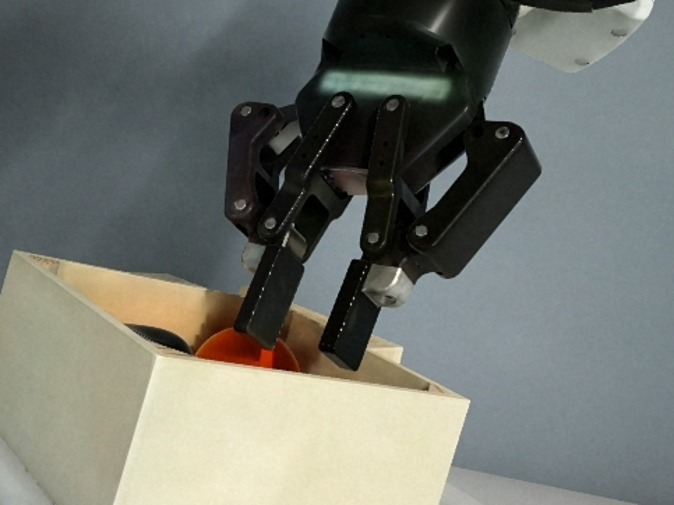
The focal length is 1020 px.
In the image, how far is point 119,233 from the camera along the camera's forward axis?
84.4 cm

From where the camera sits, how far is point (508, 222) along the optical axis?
86.8 cm

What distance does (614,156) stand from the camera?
34.12 inches

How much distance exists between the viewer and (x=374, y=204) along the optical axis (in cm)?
38.5

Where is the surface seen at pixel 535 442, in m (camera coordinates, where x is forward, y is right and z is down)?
(0.898, 0.173, 0.166)

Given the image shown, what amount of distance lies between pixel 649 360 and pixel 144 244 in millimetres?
447

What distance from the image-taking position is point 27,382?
1.186 ft

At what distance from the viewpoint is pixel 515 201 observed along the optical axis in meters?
0.388

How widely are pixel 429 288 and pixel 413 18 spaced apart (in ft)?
1.623

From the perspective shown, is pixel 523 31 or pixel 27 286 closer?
pixel 27 286

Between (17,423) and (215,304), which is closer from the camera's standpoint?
(17,423)

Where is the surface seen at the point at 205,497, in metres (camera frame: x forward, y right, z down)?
(0.315, -0.040, 0.075)

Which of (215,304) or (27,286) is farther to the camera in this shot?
(215,304)

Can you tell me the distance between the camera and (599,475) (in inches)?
35.70

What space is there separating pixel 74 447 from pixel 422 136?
0.565ft

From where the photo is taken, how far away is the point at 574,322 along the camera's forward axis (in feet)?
2.904
